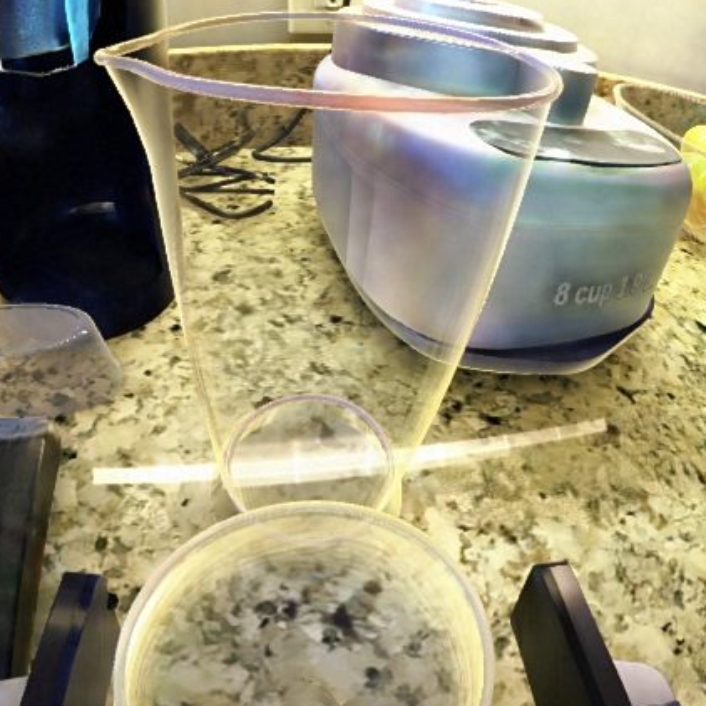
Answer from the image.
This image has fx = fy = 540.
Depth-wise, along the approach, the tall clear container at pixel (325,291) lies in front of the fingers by 14 millimetres.
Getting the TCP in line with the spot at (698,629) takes 172 millimetres to the right and 92 millimetres down.
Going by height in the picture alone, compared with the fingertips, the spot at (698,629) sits lower.
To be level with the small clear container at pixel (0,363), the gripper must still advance 125 millimetres.
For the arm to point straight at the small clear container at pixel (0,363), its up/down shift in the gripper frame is 21 millimetres down.
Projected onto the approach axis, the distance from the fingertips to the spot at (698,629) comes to 10 millimetres.
